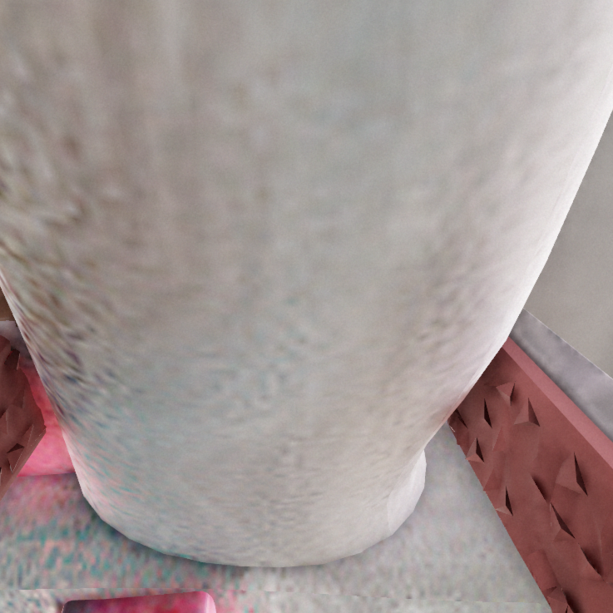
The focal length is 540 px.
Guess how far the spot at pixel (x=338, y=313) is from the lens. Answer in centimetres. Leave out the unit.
4
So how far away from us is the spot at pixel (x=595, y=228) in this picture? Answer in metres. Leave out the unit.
0.12
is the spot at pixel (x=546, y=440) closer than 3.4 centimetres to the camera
No.
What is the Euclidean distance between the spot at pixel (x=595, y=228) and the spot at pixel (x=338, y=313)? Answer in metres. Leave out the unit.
0.10
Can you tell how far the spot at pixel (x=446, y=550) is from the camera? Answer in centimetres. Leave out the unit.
7
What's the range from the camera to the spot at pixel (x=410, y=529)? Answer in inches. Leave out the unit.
3
